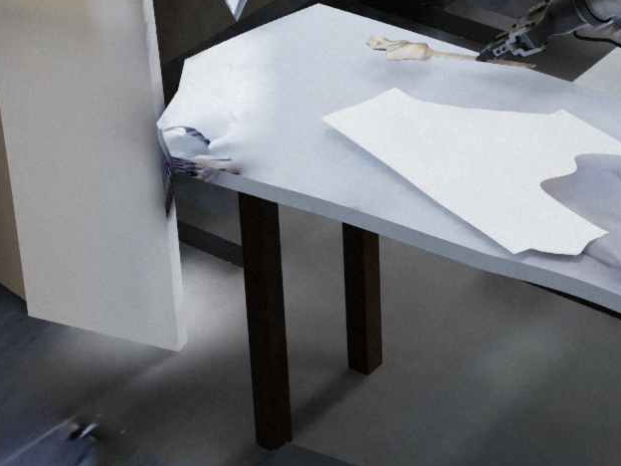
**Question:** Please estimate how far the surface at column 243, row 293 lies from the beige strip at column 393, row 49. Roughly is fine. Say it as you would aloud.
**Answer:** Seventy centimetres

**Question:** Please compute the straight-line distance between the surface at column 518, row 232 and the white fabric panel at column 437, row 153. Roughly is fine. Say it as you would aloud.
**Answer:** Twenty centimetres

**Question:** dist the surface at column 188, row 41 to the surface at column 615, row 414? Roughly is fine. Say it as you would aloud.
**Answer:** One hundred thirty-four centimetres

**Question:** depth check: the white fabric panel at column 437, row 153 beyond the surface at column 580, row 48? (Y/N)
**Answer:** N

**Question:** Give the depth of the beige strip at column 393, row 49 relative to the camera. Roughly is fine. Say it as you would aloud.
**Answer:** Two hundred ninety-six centimetres

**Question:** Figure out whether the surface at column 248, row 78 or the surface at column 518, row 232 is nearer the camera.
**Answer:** The surface at column 518, row 232

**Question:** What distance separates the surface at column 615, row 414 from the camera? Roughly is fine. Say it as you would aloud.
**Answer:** Three hundred twenty-three centimetres

